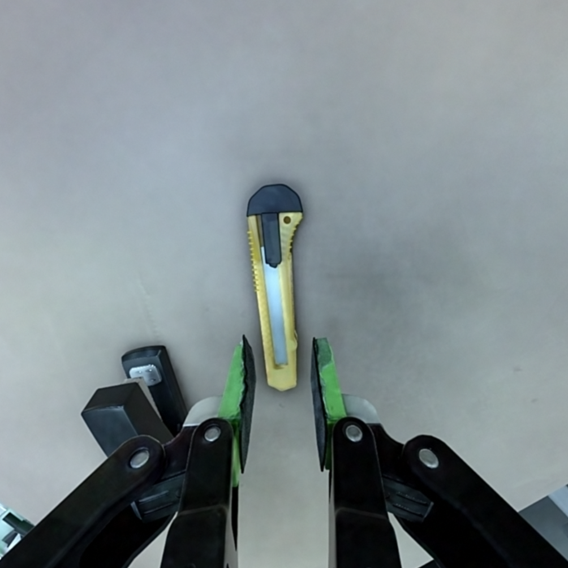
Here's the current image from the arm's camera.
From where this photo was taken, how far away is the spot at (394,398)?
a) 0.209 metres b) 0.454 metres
a)
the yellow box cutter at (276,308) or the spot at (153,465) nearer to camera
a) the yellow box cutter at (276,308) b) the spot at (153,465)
b)
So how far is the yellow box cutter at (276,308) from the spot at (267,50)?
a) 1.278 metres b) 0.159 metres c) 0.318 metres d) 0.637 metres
b)
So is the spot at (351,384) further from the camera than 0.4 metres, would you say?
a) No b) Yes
a)
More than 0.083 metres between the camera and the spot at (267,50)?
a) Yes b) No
a)
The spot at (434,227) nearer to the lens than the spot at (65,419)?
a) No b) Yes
b)
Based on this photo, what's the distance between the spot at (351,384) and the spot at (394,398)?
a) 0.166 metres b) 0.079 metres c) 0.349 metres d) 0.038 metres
d)
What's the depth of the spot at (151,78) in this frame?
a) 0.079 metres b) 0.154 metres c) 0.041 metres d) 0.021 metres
b)
